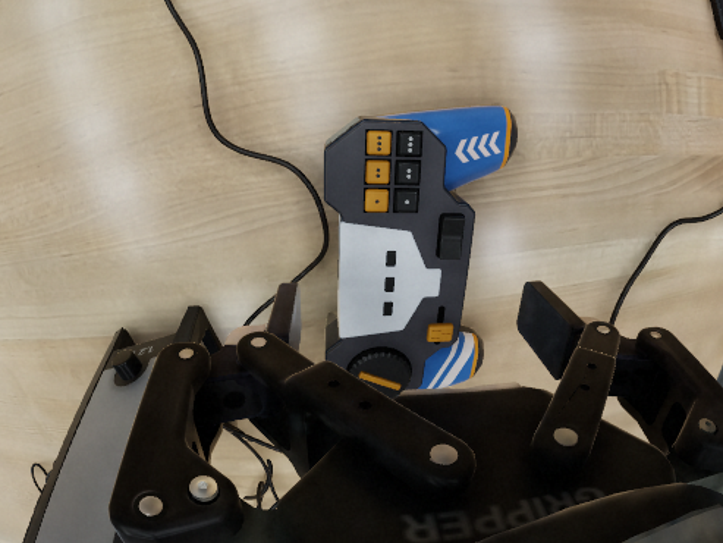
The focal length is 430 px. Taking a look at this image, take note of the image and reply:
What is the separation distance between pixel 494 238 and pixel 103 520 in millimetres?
225

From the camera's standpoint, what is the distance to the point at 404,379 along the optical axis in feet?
0.656

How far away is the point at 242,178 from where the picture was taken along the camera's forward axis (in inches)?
7.90

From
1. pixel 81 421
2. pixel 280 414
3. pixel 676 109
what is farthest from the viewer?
pixel 676 109

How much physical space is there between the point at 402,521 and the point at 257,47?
0.192 metres

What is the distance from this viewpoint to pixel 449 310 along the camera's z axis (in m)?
0.191

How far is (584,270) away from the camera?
0.780 ft

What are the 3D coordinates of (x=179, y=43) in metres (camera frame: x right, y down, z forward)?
(-0.087, -0.108, 0.170)

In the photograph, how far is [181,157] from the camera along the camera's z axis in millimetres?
193

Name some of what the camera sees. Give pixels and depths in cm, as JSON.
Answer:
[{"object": "black cable", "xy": [323, 220], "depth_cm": 20.0}]

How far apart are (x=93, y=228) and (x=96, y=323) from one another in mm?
64

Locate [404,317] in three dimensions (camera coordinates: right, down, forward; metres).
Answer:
(0.019, 0.021, 0.191)

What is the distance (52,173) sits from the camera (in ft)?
0.618

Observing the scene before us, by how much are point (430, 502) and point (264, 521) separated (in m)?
0.030

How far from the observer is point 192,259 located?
216mm

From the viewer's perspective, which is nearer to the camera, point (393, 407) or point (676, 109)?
point (393, 407)

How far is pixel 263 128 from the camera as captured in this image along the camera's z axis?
19.1cm

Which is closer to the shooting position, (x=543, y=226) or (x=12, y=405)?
(x=543, y=226)
